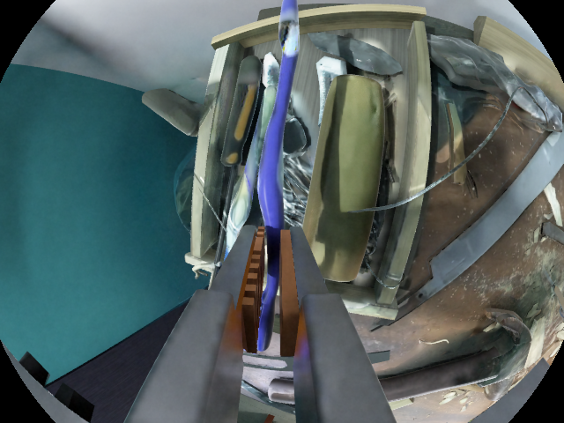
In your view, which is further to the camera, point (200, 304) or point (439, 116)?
point (439, 116)

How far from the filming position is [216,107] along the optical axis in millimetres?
130

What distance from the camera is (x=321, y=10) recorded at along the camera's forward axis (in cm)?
9.5

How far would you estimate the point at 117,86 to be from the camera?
36.1 cm

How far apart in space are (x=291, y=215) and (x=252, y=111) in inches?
3.06

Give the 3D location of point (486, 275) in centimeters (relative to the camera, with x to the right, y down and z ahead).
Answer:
(16.4, 5.1, 10.9)

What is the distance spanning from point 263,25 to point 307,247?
0.150 m

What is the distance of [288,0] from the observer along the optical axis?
6.4 cm

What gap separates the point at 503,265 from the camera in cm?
10.2

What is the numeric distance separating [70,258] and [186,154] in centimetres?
50.6

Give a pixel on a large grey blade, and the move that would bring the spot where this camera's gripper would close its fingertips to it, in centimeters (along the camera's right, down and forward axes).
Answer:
(474, 236), offset (14.3, 0.6, 3.7)

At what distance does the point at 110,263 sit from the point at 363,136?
662 mm

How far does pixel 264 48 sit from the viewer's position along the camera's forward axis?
0.138m

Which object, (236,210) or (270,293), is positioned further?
(236,210)

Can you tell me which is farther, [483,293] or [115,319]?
[115,319]

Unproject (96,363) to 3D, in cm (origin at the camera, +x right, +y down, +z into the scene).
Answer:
(-57.7, 47.3, 35.8)

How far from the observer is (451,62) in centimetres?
7.5

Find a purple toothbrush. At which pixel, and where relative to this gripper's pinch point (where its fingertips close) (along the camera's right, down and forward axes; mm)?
[289, 12], offset (7, -99, -8)

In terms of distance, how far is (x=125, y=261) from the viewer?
50.8 cm
